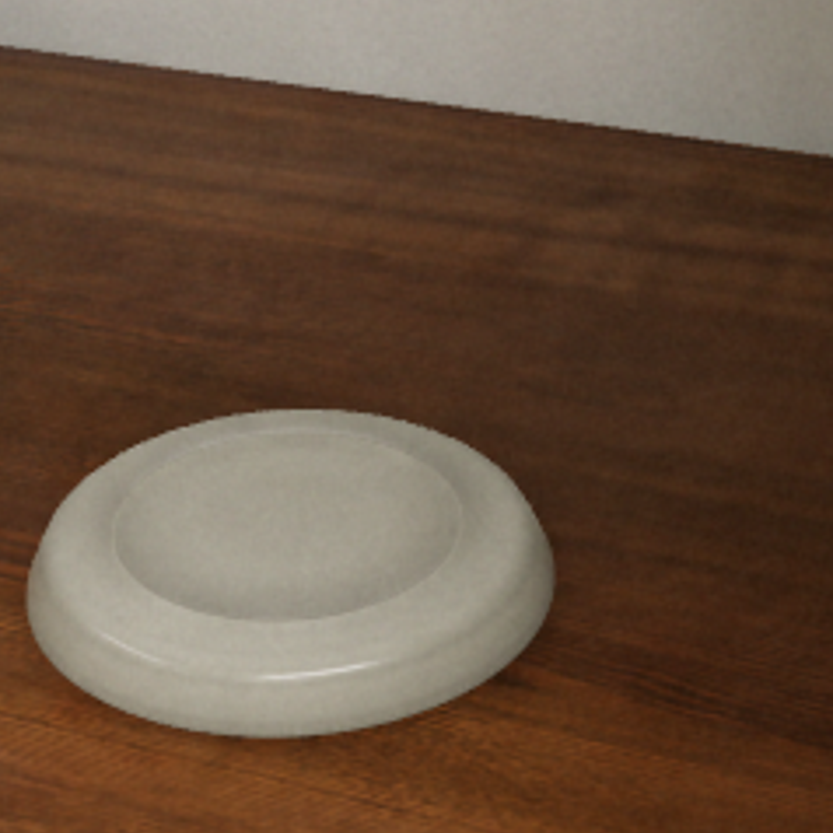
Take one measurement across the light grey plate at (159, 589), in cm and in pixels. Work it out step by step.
Real span ≈ 18.0 cm
Edges: (28, 574), (555, 574)
Span in pixels = 555 - 28 = 527 px
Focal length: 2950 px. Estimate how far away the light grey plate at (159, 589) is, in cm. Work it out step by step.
Distance = focal length * real span / span in pixels = 2950 * 18.0 / 527 = 100.8 cm
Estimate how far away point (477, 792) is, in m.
0.924
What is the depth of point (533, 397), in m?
1.127
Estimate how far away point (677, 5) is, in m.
1.278
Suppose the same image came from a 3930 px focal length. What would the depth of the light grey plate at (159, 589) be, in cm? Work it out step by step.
Distance = focal length * real span / span in pixels = 3930 * 18.0 / 527 = 134.2 cm
